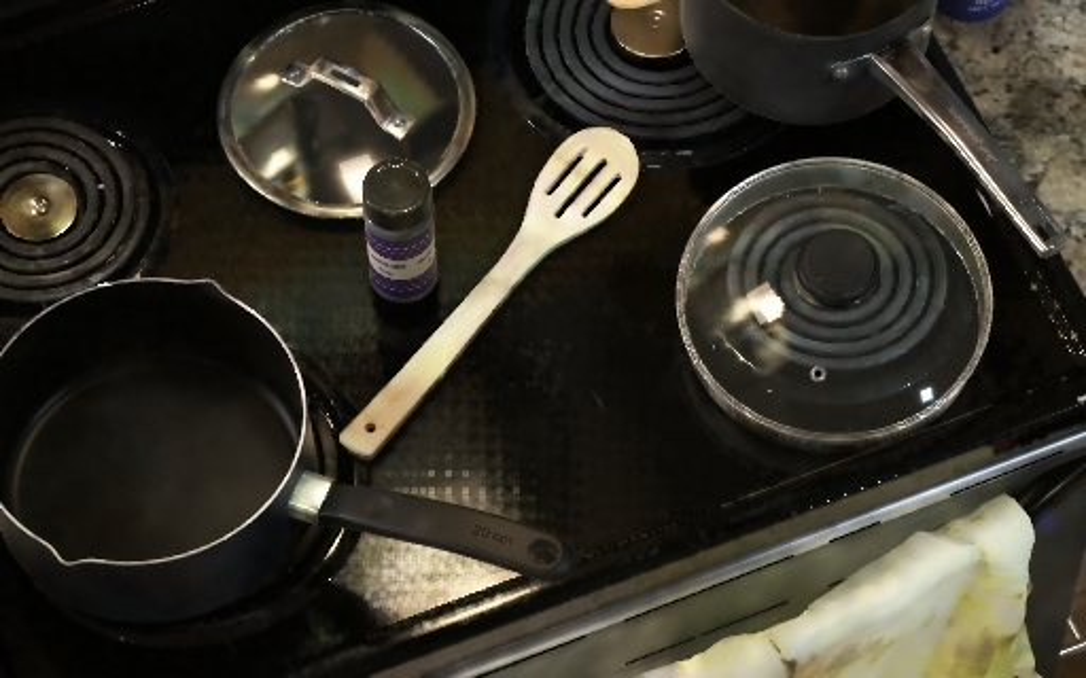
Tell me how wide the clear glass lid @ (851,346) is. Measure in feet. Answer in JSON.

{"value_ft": 0.7}

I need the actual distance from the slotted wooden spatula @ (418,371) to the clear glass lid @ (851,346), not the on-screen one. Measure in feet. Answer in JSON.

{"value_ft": 0.9}

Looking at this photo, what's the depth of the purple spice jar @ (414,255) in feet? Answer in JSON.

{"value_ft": 7.7}

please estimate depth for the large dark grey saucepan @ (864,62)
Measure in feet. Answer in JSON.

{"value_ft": 7.8}

